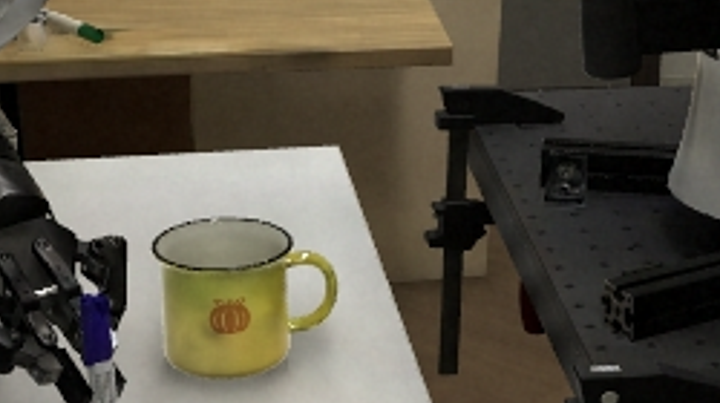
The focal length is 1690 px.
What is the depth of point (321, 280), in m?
1.323
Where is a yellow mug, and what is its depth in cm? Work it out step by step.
Position in the image: (220, 272)
Endpoints: (161, 299), (336, 299)
Size in pixels = 336 - 161 = 175 px
Actual size ≈ 12.3 cm
Depth = focal length × actual size / size in pixels = 1690 × 12.3 / 175 = 118.8 cm
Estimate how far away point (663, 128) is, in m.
1.364
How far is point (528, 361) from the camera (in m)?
2.807
